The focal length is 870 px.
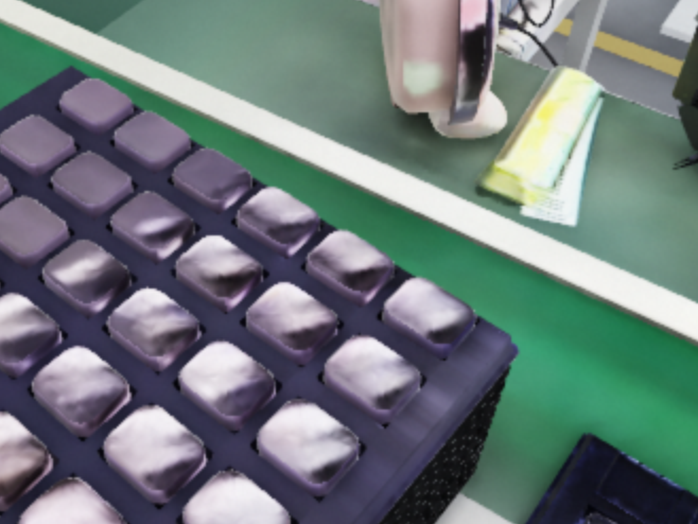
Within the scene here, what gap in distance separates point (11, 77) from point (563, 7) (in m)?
0.85

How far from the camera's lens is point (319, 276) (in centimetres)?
63.8

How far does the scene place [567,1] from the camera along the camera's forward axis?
1418 millimetres

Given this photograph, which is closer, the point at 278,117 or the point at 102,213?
the point at 102,213

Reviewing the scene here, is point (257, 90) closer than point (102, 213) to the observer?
No

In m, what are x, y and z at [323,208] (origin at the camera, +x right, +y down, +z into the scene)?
(-0.029, -0.059, 0.967)

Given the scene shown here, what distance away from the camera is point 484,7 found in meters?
0.87

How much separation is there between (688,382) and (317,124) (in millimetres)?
498

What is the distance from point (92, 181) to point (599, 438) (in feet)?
1.60

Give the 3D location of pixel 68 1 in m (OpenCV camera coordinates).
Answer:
(-0.391, -0.365, 1.196)

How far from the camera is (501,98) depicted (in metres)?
1.10

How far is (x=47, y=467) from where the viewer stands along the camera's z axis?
53.0cm

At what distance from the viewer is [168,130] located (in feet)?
2.37

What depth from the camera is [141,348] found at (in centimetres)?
58.3

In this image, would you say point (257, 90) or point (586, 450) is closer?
point (586, 450)

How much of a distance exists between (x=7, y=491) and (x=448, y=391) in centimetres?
28.6

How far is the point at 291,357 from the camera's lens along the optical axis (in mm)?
594
